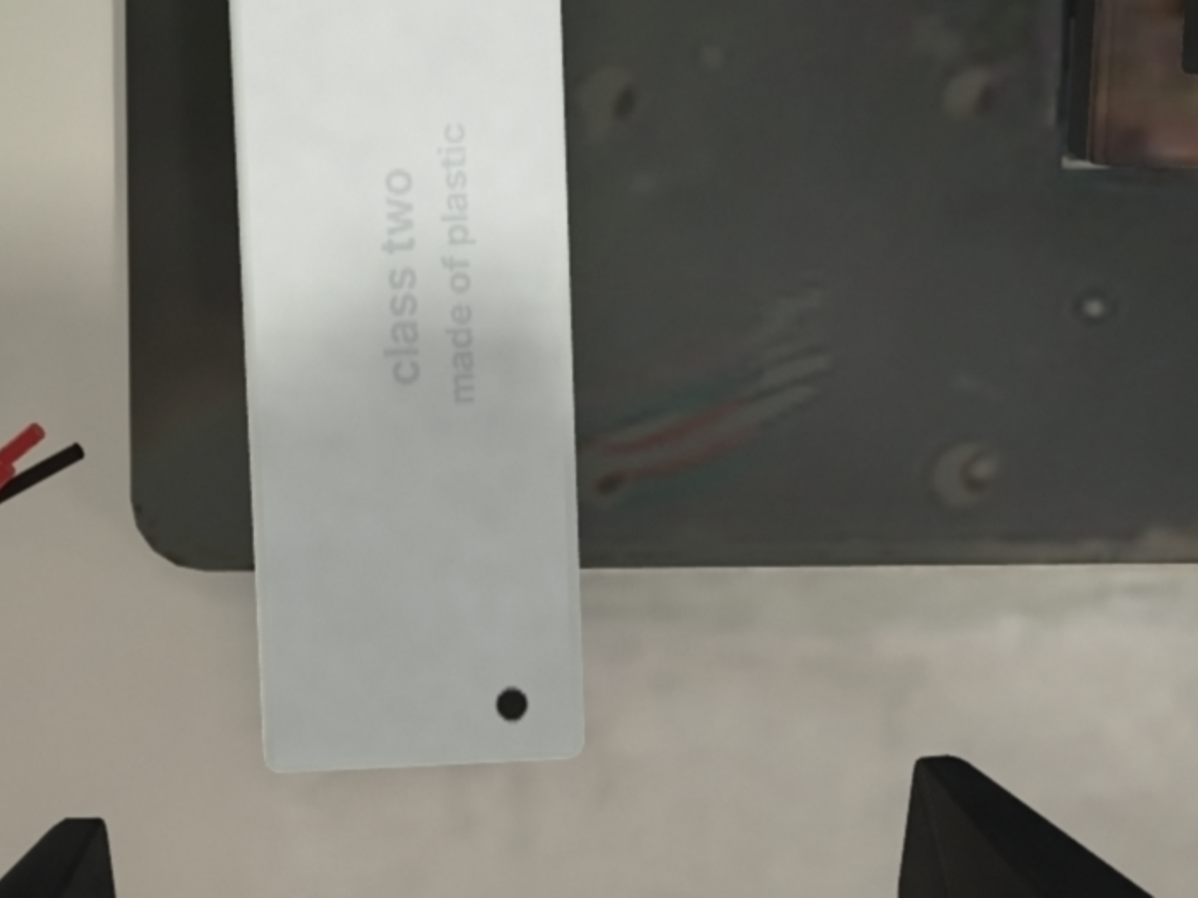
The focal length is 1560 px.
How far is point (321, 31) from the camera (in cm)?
14.0
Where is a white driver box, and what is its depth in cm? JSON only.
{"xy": [403, 650], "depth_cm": 14.4}
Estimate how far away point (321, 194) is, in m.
0.141
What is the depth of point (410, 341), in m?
0.142
